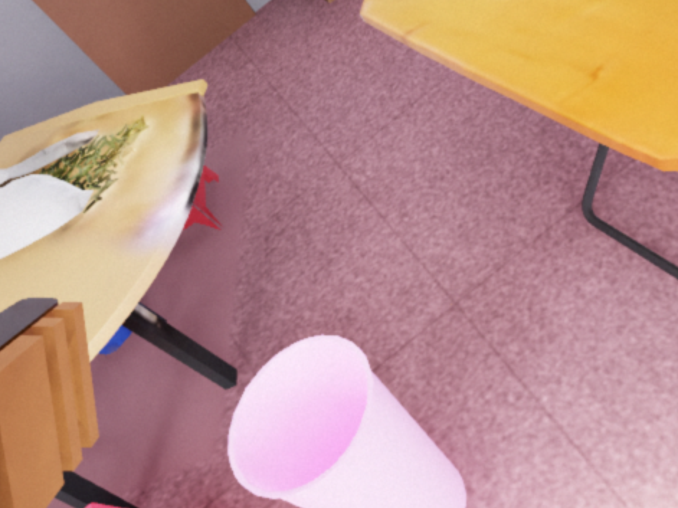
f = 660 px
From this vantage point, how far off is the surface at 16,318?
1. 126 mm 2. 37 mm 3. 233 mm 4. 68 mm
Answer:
4.
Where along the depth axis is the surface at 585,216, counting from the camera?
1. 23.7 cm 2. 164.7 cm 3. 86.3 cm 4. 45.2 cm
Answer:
2.
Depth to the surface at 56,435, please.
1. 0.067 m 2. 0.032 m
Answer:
1.
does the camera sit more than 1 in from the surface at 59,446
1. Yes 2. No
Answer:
1.
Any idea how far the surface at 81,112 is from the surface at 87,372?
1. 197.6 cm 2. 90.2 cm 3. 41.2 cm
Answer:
1.
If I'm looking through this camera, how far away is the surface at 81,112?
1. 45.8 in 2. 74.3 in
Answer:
2.
